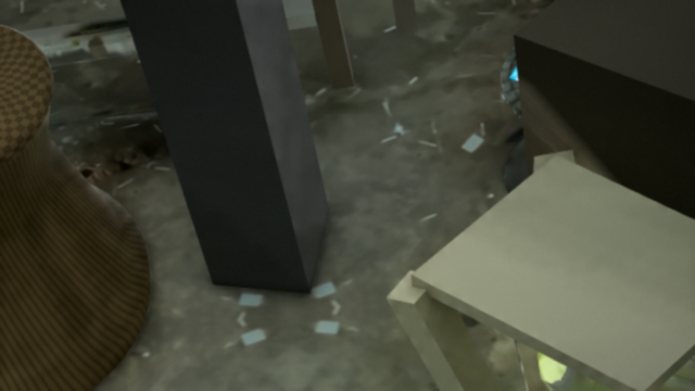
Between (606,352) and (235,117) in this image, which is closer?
(606,352)

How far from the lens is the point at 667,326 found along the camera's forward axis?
6.793 feet

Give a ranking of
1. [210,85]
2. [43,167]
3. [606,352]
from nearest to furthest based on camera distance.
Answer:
[606,352], [210,85], [43,167]

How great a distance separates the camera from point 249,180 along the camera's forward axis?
2.456 metres

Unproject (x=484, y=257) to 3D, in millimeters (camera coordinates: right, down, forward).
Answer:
(153, 70, 2147)

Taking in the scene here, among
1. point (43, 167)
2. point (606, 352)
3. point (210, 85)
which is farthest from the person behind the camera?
point (43, 167)

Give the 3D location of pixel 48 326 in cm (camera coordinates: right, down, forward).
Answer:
(-39.8, 17.4, 255.5)

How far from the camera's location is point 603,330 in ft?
6.807

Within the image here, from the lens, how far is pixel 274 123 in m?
2.382

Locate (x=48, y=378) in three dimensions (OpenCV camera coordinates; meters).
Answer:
(-0.401, 0.245, 2.574)

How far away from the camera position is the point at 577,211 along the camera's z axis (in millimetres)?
2173

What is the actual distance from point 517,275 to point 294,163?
47.4 centimetres

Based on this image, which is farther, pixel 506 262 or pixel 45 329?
pixel 45 329

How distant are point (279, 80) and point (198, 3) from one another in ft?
0.776

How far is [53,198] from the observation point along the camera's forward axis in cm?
253.1

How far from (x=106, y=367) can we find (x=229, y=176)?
1.133 feet

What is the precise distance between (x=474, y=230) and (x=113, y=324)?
2.140 ft

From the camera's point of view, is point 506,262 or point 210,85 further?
point 210,85

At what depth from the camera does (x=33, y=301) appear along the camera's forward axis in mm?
2537

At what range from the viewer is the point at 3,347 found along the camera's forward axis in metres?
2.548

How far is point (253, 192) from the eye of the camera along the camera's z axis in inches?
97.51

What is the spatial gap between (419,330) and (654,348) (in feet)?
0.904

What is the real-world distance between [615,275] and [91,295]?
79.5 centimetres
